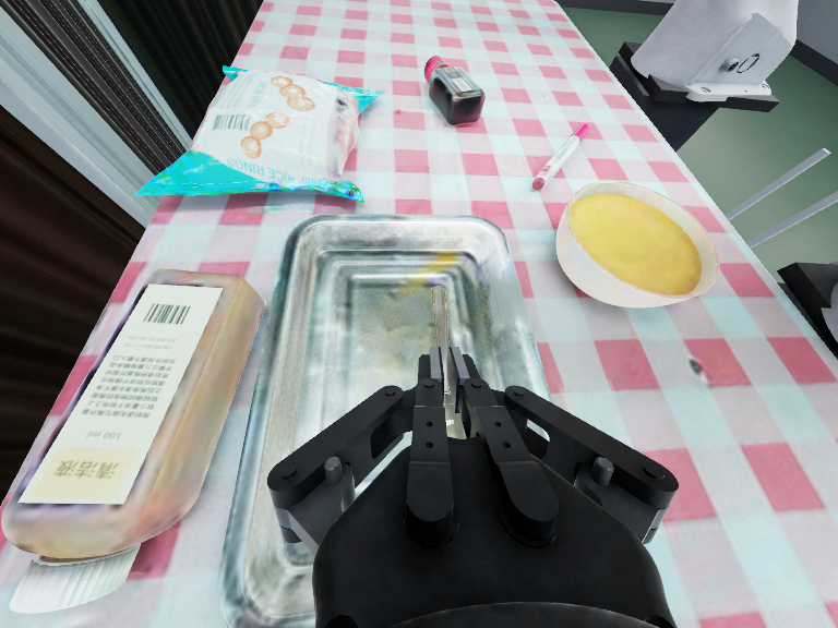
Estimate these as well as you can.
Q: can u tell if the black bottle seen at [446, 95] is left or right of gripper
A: right
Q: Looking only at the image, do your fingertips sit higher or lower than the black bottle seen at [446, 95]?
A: lower
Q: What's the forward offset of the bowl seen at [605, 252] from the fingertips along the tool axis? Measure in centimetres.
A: approx. 6.6cm
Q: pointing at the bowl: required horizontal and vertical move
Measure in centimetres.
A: right 12.9cm, then up 6.1cm
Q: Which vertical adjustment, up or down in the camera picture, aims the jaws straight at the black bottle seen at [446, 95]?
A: up
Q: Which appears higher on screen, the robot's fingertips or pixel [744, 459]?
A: the robot's fingertips
